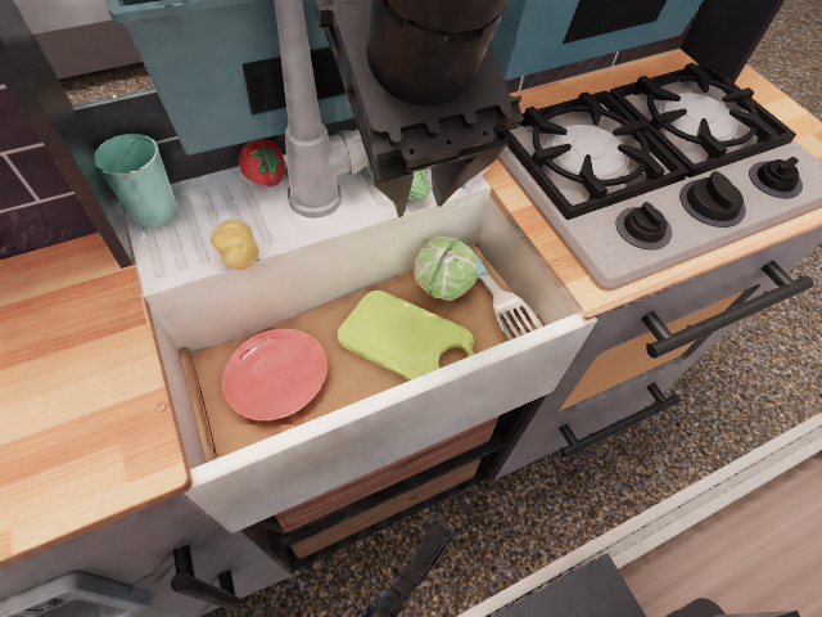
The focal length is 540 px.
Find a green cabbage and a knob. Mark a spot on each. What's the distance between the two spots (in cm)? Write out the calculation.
Green cabbage: pixel (451, 274), depth ~ 49.9 cm
Knob: pixel (644, 221), depth ~ 46.3 cm
Difference in the image plane ~ 16.8 cm
Depth difference = 49.9 - 46.3 = 3.6 cm
Straight-line distance = sqrt(difference in the image plane**2 + depth difference**2) = sqrt(16.8**2 + 3.6**2) = 17.2 cm
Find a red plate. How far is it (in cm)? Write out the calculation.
Pixel: (266, 366)
Edge pixels: (223, 374), (325, 374)
Size in pixels = 325 - 223 = 102 px
Actual size ~ 9.4 cm
Distance from the camera = focal length * actual size / size in pixels = 540 * 9.4 / 102 = 49.8 cm
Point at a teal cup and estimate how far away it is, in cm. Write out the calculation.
Pixel: (139, 196)
Edge pixels: (117, 195), (163, 162)
Size in pixels = sqrt((163 - 117)**2 + (195 - 162)**2) = 57 px
Actual size ~ 4.5 cm
Distance from the camera = focal length * actual size / size in pixels = 540 * 4.5 / 57 = 42.6 cm
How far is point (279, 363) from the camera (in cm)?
50.2
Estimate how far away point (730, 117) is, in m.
0.56
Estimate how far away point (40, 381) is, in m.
0.39
